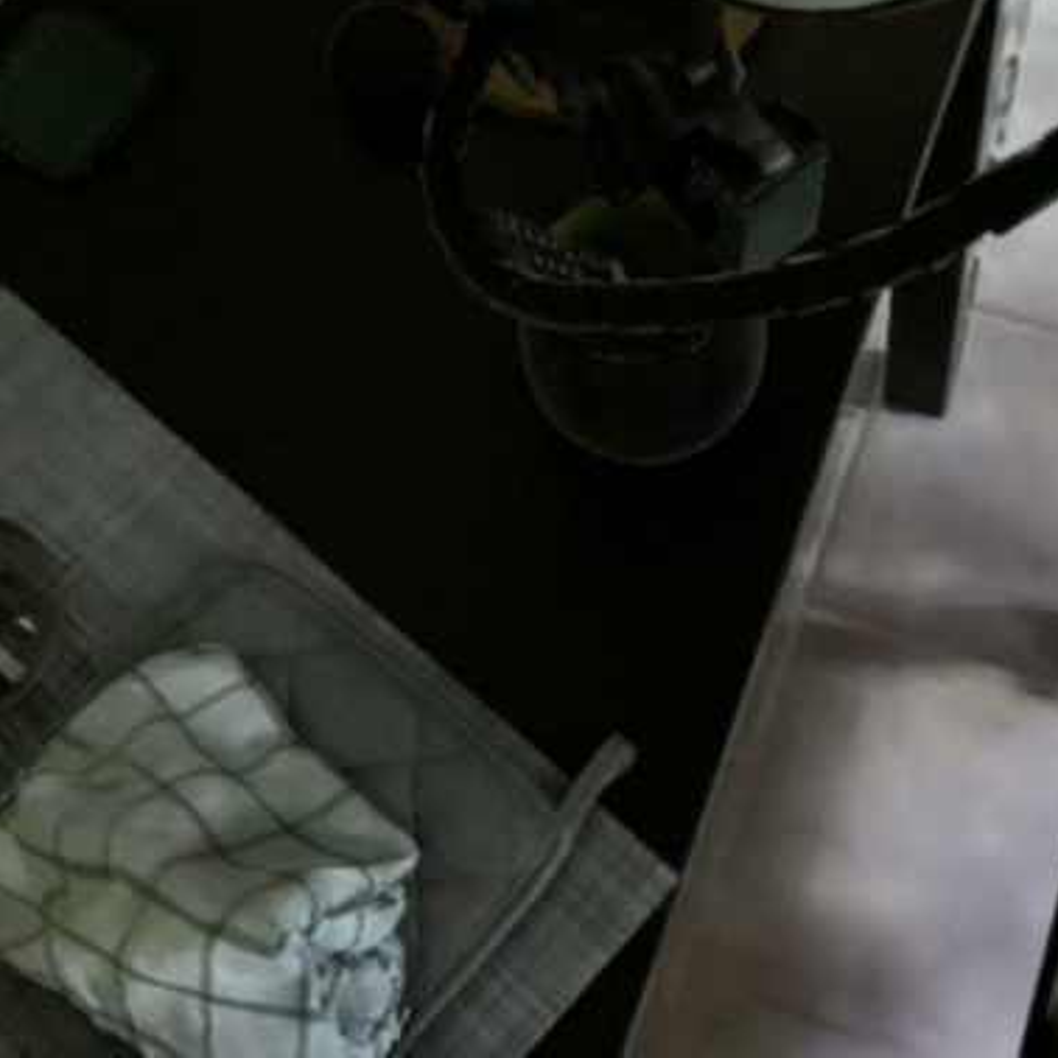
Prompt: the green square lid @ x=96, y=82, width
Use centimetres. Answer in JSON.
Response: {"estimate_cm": 9.3}

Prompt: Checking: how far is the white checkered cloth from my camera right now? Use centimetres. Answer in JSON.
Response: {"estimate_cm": 70.6}

